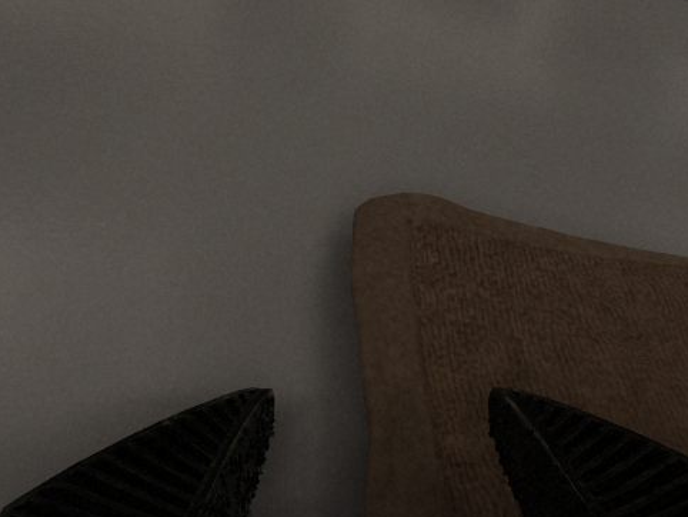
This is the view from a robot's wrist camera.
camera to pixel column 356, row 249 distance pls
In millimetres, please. around 164 mm
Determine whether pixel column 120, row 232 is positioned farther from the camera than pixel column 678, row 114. nope
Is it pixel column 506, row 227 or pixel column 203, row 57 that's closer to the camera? pixel column 506, row 227
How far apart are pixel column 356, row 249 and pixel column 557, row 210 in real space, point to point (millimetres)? around 93 mm
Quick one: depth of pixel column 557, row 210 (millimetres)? around 214 mm
